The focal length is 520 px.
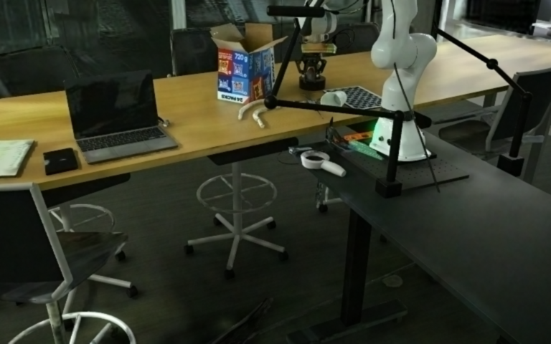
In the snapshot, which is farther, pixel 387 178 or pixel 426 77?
pixel 426 77

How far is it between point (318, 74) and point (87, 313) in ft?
4.674

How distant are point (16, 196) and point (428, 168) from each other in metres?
1.263

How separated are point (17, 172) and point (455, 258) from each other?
1.323m

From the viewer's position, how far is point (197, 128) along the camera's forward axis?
1.994 meters

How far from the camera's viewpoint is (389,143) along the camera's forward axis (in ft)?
5.862

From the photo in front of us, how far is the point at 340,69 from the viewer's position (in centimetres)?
280.5

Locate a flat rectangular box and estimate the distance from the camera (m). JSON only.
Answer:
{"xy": [69, 163], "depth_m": 1.678}

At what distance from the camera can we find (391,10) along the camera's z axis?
165.9cm

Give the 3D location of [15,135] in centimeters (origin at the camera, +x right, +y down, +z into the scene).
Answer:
(-95.9, -13.4, 190.4)

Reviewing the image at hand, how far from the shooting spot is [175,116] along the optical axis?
83.10 inches

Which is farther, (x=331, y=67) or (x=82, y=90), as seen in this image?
(x=331, y=67)

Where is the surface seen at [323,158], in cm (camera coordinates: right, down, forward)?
(17.0, -4.9, 181.0)

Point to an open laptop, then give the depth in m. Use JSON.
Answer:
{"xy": [130, 106], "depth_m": 1.909}

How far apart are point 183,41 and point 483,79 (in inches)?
61.74

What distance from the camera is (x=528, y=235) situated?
1.412 meters

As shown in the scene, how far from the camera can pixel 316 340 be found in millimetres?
2271

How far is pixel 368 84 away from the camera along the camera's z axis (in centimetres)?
255.8

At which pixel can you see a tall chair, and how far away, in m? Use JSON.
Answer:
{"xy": [54, 265], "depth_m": 1.432}

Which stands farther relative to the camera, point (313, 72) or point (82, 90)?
point (313, 72)
